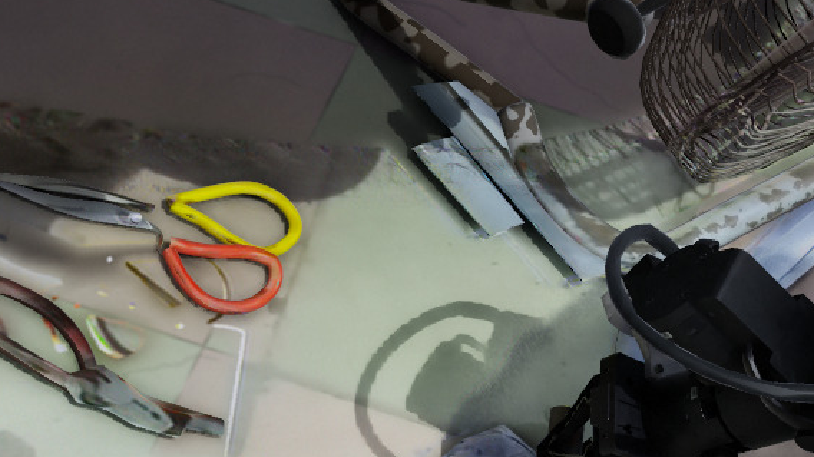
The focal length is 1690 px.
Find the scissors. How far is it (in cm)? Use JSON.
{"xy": [198, 248], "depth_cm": 127.0}
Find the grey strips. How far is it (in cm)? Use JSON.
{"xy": [480, 136], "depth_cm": 132.3}
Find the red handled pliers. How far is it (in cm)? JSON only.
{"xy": [83, 386], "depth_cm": 121.4}
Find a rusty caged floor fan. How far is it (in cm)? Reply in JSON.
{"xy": [810, 60], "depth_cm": 103.7}
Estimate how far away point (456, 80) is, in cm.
134.3
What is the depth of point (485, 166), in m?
1.314
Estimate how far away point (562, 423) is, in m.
1.092
